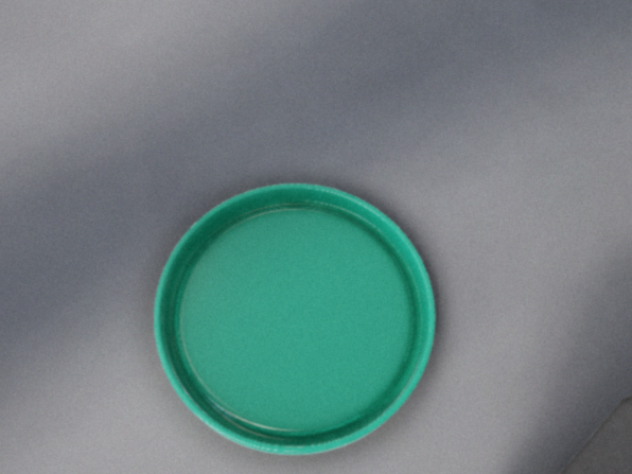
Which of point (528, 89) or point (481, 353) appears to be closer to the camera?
point (481, 353)

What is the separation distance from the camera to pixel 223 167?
0.26 metres

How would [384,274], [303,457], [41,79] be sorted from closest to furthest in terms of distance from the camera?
1. [303,457]
2. [384,274]
3. [41,79]

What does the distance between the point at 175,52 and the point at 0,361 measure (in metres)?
0.13

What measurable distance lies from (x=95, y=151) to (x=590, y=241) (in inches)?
7.20

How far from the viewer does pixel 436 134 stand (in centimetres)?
27.3

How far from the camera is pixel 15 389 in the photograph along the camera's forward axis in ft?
0.75

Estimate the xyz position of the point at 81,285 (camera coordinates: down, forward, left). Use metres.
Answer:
(0.017, 0.244, 0.080)

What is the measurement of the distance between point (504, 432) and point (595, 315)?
0.173ft

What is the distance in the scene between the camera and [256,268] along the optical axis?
24.4 centimetres

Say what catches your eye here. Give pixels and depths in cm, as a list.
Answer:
- round green tray (315, 346): 23.4 cm

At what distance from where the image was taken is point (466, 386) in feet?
0.77

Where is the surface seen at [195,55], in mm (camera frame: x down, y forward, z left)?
(-72, 284, 48)

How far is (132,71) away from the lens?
11.04 inches

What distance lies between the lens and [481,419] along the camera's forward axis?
0.23 metres

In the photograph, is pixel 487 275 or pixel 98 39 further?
pixel 98 39

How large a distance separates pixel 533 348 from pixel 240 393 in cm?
9.8

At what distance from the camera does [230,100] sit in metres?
0.28
